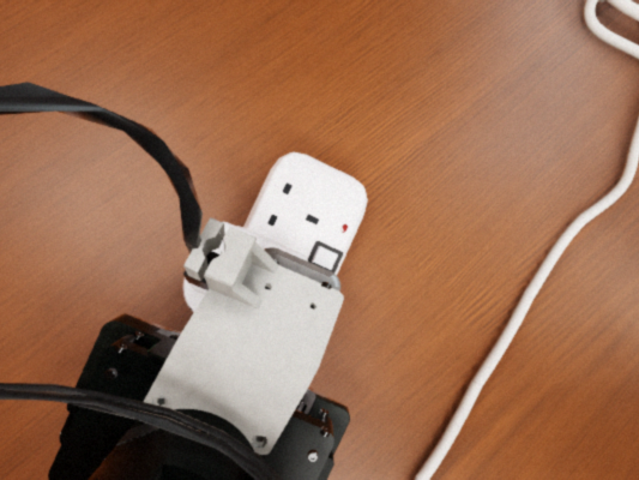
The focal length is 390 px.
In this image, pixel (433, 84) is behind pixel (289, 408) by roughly 160 mm.
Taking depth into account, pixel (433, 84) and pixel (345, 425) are 260 mm apart.
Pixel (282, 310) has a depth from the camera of 158 mm.
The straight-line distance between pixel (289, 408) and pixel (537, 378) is 256 mm.
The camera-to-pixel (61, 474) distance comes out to 165 mm.
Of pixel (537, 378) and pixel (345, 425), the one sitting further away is pixel (537, 378).
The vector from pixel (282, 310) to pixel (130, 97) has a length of 206 mm.
